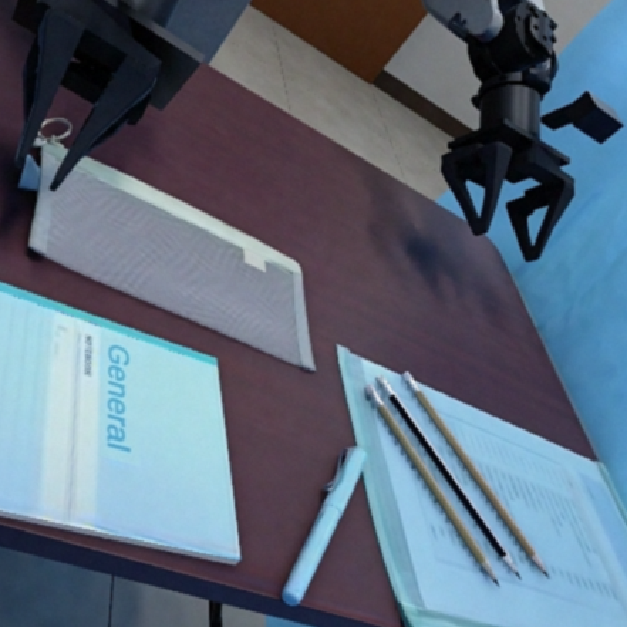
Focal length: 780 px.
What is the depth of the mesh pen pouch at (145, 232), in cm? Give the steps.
Real size ~ 22.8 cm
Endpoints: (22, 171), (305, 313)
Size in pixels = sqrt((305 - 22)**2 + (313 - 171)**2) = 317 px
Depth = focal length * real size / size in pixels = 780 * 22.8 / 317 = 56.1 cm
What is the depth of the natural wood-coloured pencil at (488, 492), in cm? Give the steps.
Real size ~ 18.3 cm
Endpoints: (404, 372), (548, 578)
Size in pixels = sqrt((548 - 404)**2 + (578 - 372)**2) = 251 px
Depth = focal length * real size / size in pixels = 780 * 18.3 / 251 = 56.9 cm
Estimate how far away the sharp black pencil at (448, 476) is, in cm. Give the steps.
Real size ~ 17.5 cm
Endpoints: (377, 375), (521, 579)
Size in pixels = sqrt((521 - 377)**2 + (579 - 375)**2) = 250 px
Depth = focal length * real size / size in pixels = 780 * 17.5 / 250 = 54.6 cm
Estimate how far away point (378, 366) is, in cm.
62.1
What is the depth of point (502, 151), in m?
0.689
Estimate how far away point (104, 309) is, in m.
0.475
